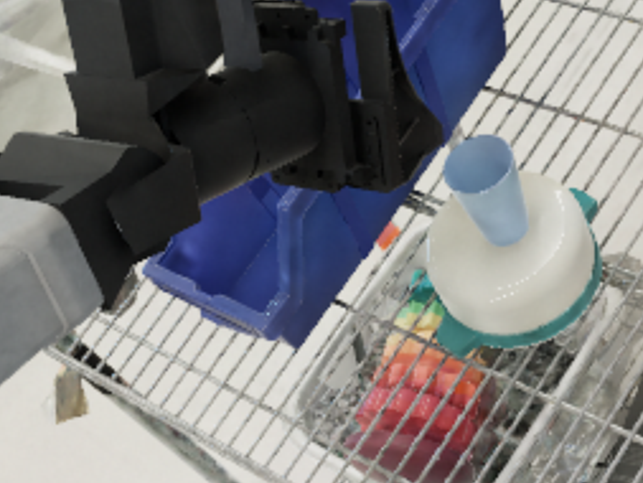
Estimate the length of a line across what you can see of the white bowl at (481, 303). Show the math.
Actual size ≈ 12.7 cm
Opposite edges: (427, 273), (599, 249)
Size in pixels = √((599 − 427)² + (273 − 249)²) = 174 px
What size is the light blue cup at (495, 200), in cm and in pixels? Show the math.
Actual size ≈ 8.0 cm
Opposite edges: (465, 140), (516, 241)
Size in pixels = √((516 − 465)² + (241 − 140)²) = 113 px
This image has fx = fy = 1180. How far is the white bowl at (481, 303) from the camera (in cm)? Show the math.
Depth = focal length × actual size / size in pixels = 1180 × 12.7 / 174 = 86.1 cm
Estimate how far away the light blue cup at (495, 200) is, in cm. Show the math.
Depth = focal length × actual size / size in pixels = 1180 × 8.0 / 113 = 83.5 cm
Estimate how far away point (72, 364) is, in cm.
100.8
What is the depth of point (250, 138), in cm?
59.0
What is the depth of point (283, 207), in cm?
82.7
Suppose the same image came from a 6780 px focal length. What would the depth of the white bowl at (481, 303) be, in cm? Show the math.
Depth = focal length × actual size / size in pixels = 6780 × 12.7 / 174 = 494.9 cm
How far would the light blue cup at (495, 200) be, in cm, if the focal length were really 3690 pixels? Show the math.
Depth = focal length × actual size / size in pixels = 3690 × 8.0 / 113 = 261.2 cm
